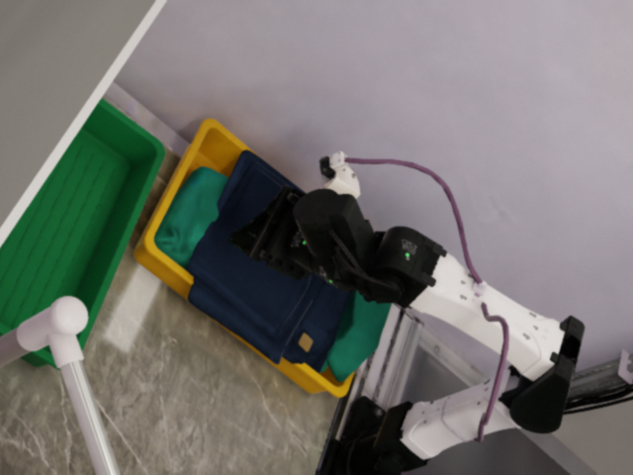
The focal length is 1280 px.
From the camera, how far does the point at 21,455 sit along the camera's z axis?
152.4 centimetres

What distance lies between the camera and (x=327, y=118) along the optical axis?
1.782m

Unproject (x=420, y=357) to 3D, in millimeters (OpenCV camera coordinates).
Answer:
(165, 190, 2019)

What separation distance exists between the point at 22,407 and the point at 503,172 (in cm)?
71.0

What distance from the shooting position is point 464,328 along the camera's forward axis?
1.511 m

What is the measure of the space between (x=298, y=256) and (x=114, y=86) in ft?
1.511

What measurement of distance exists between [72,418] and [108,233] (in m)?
0.253

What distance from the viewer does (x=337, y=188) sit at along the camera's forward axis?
5.212 ft

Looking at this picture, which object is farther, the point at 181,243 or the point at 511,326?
the point at 181,243

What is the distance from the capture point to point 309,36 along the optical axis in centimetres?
167.5

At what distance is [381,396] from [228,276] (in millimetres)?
349

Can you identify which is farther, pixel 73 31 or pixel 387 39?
pixel 387 39

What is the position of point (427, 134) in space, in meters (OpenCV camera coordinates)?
(0.152, -0.141, 1.747)

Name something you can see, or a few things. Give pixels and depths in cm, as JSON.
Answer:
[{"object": "yellow tray", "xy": [218, 141], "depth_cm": 183.9}]

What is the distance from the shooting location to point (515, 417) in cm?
156.1

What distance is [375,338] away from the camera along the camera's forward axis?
73.31 inches

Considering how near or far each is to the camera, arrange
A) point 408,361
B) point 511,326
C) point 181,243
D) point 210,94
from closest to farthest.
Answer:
point 511,326, point 181,243, point 210,94, point 408,361

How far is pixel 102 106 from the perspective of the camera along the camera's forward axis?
1.702 meters
